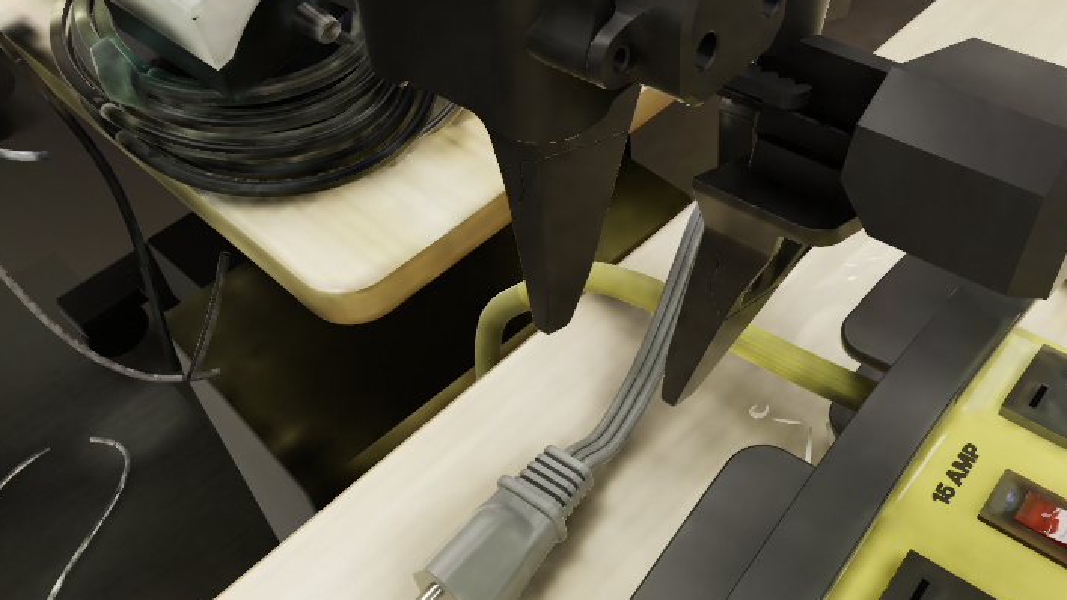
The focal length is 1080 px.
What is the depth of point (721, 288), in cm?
23.4
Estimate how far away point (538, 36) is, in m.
0.158
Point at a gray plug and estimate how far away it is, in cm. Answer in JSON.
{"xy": [479, 572], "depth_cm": 26.9}
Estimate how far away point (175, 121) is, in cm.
42.6
